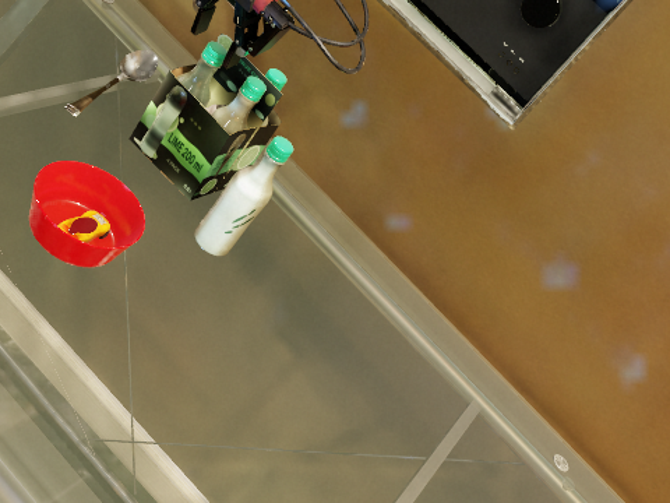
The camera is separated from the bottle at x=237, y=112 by 1.016 metres.
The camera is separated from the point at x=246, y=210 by 0.981 metres.
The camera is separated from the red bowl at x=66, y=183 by 0.929 metres.
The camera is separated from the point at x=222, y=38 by 1.042 metres.
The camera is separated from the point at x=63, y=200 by 0.938 metres.
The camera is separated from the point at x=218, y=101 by 1.071 metres.
